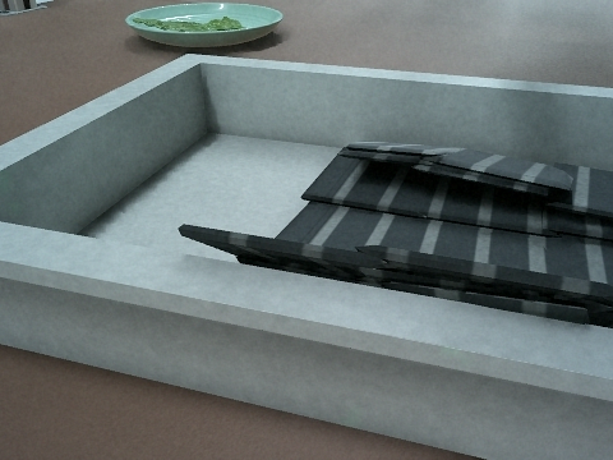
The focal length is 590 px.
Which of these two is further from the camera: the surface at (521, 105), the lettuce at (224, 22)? It's the lettuce at (224, 22).
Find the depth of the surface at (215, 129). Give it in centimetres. I'd say 45.5 cm.
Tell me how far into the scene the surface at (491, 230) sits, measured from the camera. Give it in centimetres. The camera is 30.7 cm from the surface at (491, 230).
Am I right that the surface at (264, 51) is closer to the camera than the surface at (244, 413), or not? No
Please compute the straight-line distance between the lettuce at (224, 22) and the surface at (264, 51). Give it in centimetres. That's roughly 8.0 cm.
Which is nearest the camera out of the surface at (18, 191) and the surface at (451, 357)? The surface at (451, 357), by the look of it.
